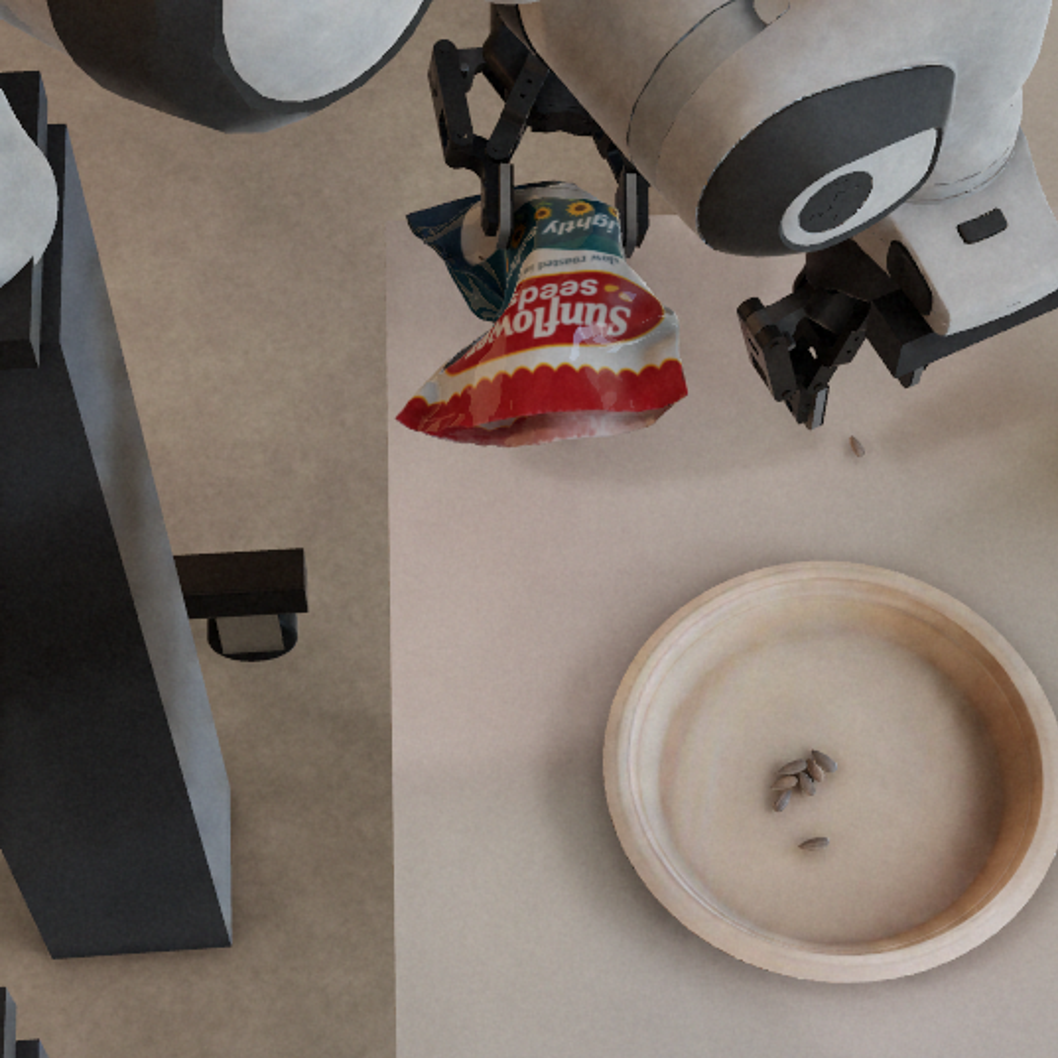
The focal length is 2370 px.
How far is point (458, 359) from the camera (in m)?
1.169
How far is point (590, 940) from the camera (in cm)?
110.4
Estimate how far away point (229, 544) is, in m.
2.057
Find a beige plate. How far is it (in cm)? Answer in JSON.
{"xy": [952, 777], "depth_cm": 115.2}
